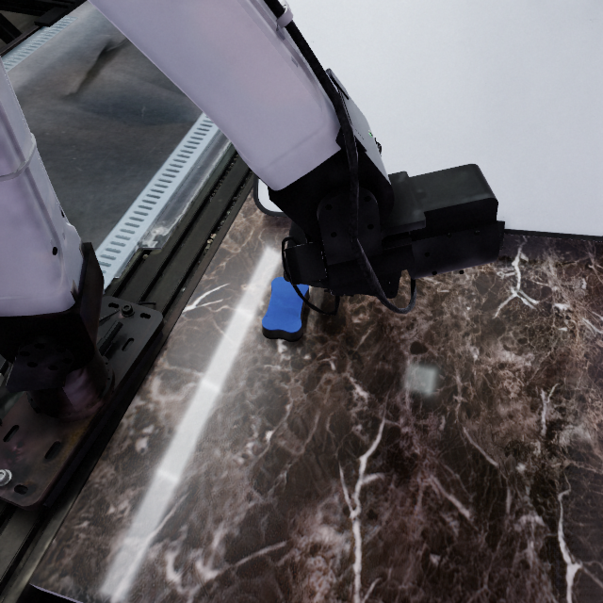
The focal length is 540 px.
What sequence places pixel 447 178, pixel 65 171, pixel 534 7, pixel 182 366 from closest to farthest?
pixel 447 178
pixel 182 366
pixel 534 7
pixel 65 171

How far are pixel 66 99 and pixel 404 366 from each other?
649 millimetres

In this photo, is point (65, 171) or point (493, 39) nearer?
point (493, 39)

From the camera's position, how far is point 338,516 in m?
0.43

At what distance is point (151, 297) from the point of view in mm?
569

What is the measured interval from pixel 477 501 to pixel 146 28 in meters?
0.41

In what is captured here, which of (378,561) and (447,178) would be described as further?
(378,561)

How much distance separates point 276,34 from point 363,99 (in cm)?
37.7

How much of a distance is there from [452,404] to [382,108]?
33.3 centimetres

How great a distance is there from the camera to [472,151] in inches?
23.65

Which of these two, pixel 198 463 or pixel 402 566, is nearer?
pixel 402 566

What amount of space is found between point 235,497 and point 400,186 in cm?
27.7

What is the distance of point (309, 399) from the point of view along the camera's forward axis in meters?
0.49

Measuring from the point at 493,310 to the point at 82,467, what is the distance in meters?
0.42

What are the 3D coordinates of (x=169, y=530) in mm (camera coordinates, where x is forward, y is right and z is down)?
(419, -103, 179)

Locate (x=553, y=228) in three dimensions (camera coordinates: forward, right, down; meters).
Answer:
(0.604, 0.284, -0.082)

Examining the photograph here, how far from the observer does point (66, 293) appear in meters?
0.34

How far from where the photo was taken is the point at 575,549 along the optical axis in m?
0.42

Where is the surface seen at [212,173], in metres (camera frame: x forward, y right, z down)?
(0.703, -0.117, -0.167)

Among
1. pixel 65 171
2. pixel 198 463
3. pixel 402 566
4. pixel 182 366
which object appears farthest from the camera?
pixel 65 171

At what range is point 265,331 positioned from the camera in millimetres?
530

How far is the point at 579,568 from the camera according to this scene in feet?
1.34

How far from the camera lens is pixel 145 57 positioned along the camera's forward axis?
890 millimetres
